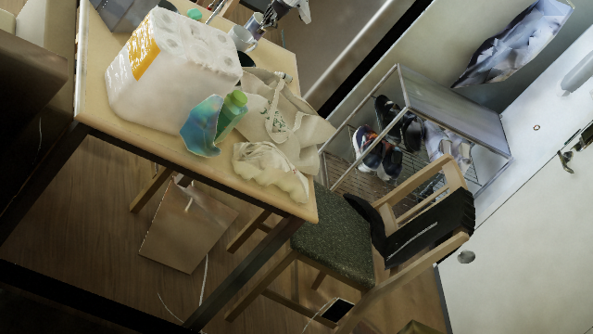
distance camera the spot at (91,157)
Reply in plain English.
Looks like 499 centimeters.

What distance is the toilet paper pack seen at (182,54) from the camera at? Reply in plain English.
381 centimeters or so.

The blue package seen at (199,129) is how far from the camera? Reply in plain English.
I'd say 395 centimeters.

Which is closest to the camera between the crumpled whitish bag seen at (263,157) and the spot at (575,116)? Reply in plain English.
the crumpled whitish bag seen at (263,157)

